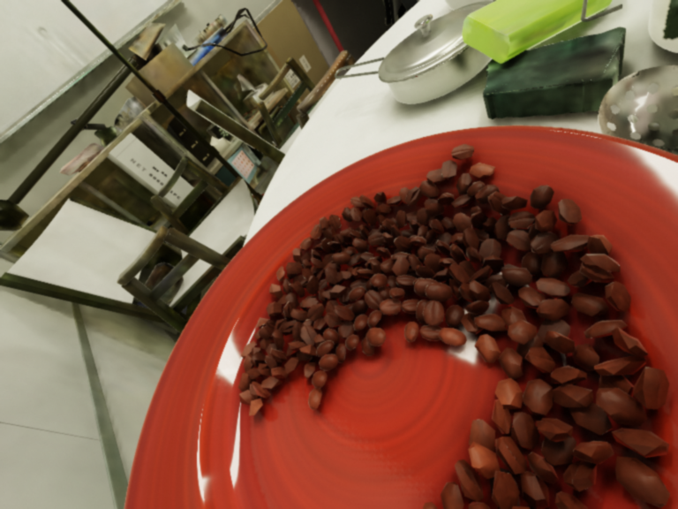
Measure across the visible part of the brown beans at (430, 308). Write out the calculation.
Real size ≈ 2.0 cm
Endpoints: (422, 324), (445, 284)
Apparent size = √((445 - 422)² + (324 - 284)²) = 46 px
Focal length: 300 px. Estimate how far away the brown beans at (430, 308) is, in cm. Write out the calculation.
Depth = focal length × real size / apparent size = 300 × 2.0 / 46 = 13.0 cm
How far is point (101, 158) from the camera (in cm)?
116.3
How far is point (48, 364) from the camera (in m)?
0.60
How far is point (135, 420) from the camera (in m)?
0.61
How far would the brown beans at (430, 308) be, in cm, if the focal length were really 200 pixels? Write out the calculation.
Depth = focal length × real size / apparent size = 200 × 2.0 / 46 = 8.7 cm
